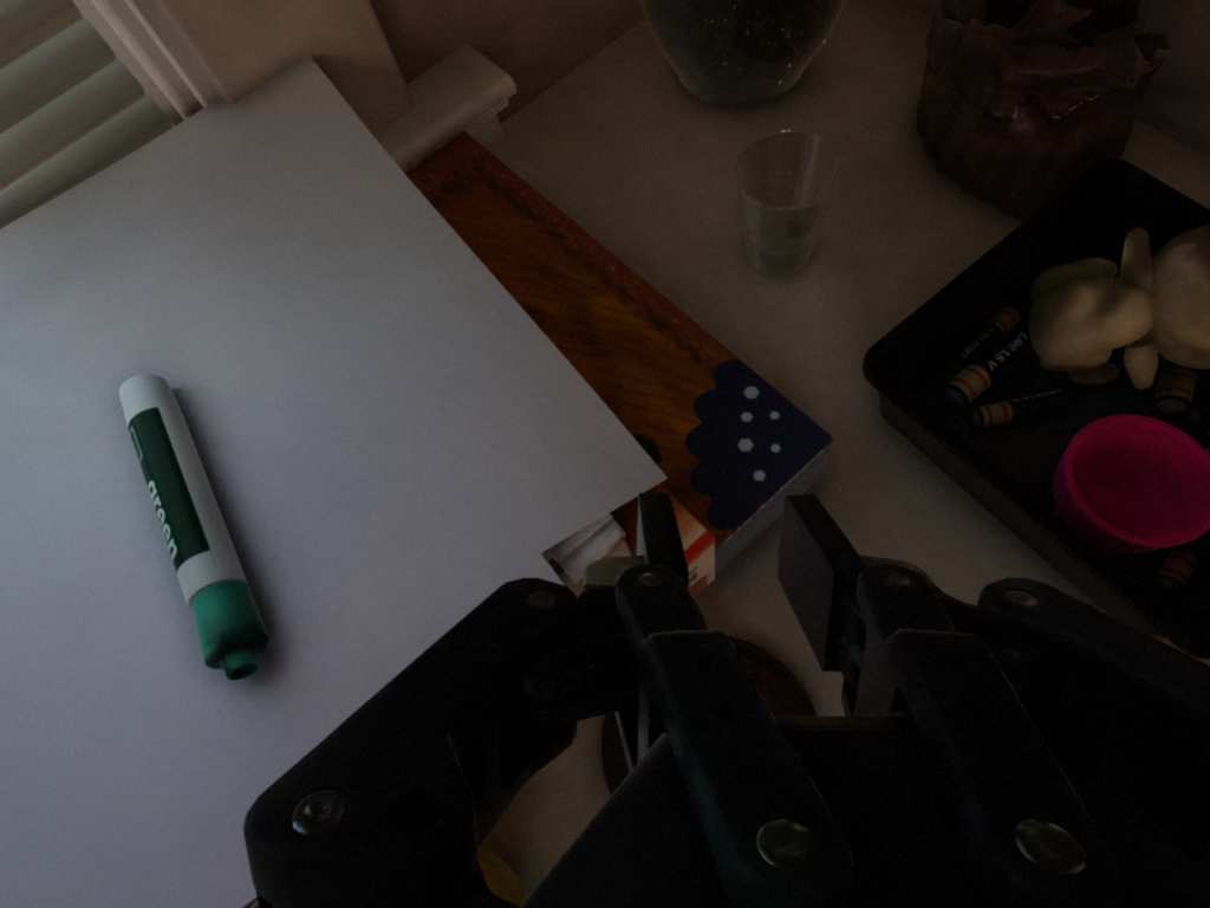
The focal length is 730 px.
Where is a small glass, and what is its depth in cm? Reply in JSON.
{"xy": [795, 186], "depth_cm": 39.4}
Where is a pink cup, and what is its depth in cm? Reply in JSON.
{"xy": [1118, 505], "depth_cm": 33.1}
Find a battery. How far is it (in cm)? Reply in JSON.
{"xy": [988, 369], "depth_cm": 35.4}
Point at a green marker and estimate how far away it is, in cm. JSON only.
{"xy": [184, 516], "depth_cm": 24.0}
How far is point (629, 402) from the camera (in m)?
0.33
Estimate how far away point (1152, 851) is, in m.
0.08
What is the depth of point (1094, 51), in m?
0.32
